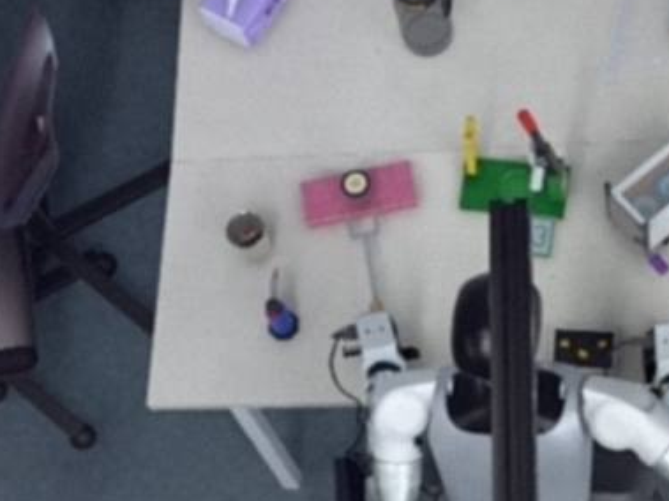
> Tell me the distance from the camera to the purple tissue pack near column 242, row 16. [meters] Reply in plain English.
About 3.29 m.
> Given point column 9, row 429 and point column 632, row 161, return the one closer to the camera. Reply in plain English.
Point column 632, row 161 is closer.
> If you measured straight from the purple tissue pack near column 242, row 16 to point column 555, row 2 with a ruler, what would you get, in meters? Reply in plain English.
Around 0.48 m, point to point.
